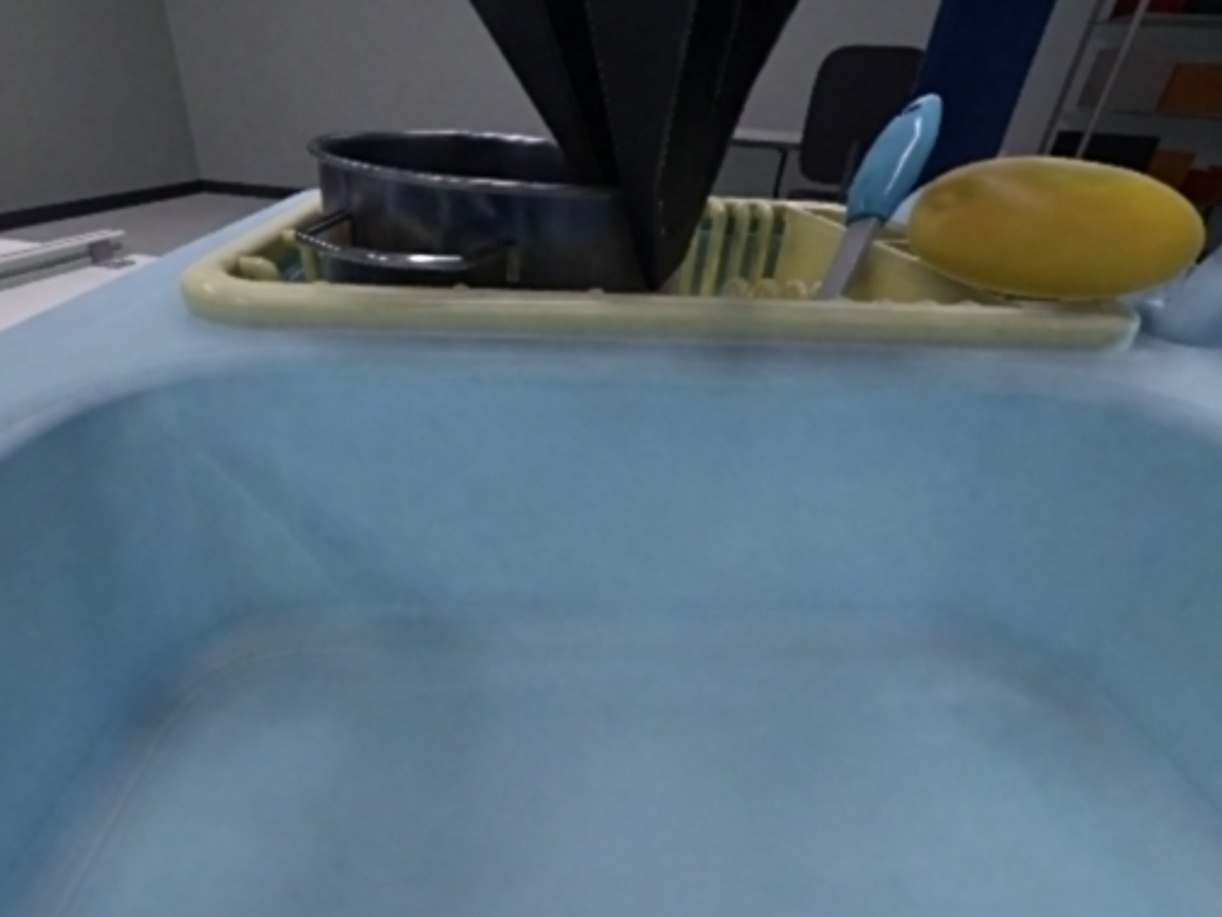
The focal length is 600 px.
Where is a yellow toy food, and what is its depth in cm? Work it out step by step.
Pixel: (1065, 246)
Edges: (1055, 157), (1055, 297)
Apparent size = 297 - 157 = 140 px
True size ≈ 2.8 cm
Distance = focal length * true size / apparent size = 600 * 2.8 / 140 = 12.0 cm
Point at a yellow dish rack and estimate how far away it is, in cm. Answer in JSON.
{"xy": [1002, 323], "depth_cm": 11.0}
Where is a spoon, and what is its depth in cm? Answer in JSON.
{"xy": [886, 173], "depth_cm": 16.9}
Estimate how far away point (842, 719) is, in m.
0.11
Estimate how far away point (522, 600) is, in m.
0.12
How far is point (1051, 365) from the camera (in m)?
0.11
